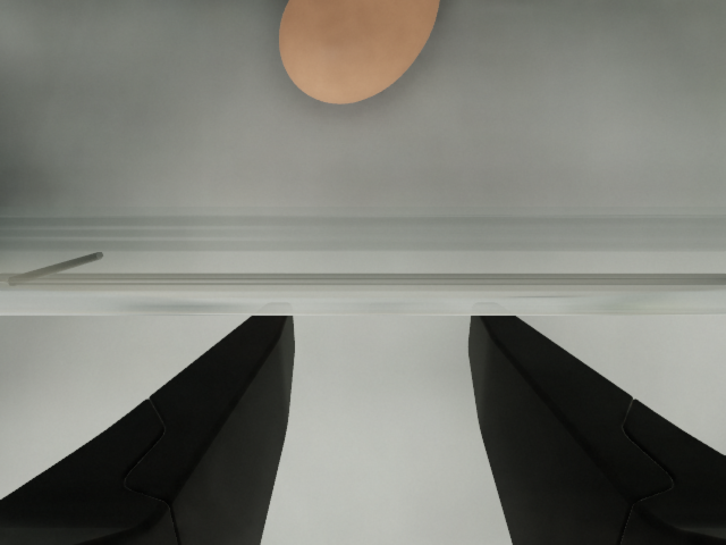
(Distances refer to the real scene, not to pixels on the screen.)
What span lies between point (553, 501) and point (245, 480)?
0.122 ft

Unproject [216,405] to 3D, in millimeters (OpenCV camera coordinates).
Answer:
(-17, 15, 66)

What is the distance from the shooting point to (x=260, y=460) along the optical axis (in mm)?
79

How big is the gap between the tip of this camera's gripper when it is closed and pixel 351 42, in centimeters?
10.3

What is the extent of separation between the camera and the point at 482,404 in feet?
0.298

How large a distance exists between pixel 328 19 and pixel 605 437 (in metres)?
0.146

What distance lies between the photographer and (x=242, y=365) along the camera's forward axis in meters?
0.075

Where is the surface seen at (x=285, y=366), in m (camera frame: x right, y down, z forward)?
(-0.012, 0.015, 0.090)

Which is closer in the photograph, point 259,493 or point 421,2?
point 259,493

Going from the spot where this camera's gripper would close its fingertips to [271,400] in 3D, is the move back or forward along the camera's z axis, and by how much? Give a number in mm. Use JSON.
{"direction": "back", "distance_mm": 20}

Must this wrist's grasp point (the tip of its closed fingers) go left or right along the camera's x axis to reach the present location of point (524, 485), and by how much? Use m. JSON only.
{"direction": "right", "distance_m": 0.018}

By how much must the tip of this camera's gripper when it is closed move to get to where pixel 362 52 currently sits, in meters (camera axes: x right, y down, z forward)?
(-0.004, -0.076, 0.070)

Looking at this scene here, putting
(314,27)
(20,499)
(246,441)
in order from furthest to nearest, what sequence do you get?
(314,27) > (246,441) > (20,499)

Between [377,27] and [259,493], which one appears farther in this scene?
[377,27]

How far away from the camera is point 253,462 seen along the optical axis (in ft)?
0.247

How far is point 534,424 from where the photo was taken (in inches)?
2.78

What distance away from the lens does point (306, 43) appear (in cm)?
17.2

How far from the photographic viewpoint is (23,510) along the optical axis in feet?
0.162

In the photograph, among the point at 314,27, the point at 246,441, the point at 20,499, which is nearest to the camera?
the point at 20,499

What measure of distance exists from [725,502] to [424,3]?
0.536 ft

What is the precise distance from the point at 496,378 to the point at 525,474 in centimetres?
1.4

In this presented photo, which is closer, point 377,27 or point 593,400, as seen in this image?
point 593,400

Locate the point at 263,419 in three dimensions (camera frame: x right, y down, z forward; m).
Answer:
(-0.014, 0.020, 0.079)

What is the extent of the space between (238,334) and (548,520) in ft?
0.158

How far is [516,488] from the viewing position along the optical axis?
7.8 cm

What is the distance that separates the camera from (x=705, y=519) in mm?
48

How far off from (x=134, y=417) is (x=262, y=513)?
28 mm
